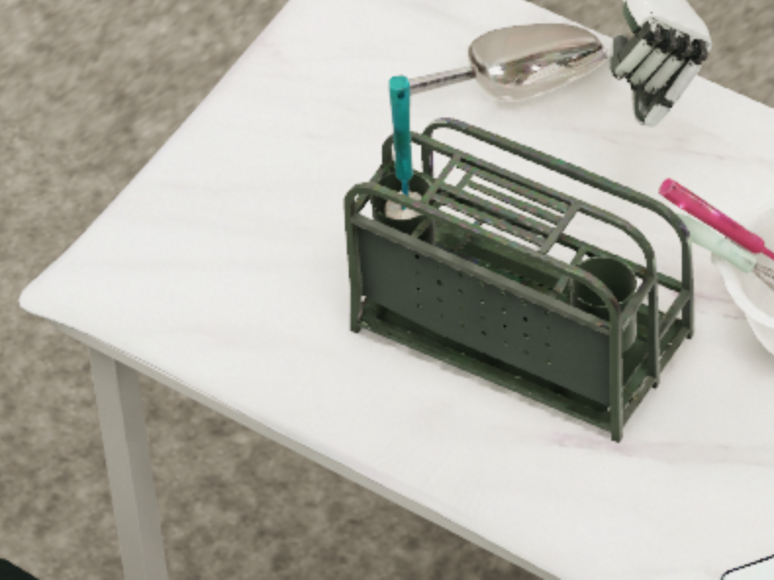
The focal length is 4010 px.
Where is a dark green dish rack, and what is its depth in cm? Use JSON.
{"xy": [512, 326], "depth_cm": 443.0}
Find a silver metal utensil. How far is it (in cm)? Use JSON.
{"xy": [492, 59], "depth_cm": 485.6}
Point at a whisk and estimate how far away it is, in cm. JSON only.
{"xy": [727, 247], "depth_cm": 445.2}
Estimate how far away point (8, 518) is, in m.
5.333
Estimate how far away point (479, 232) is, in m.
4.336
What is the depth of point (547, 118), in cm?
480.1
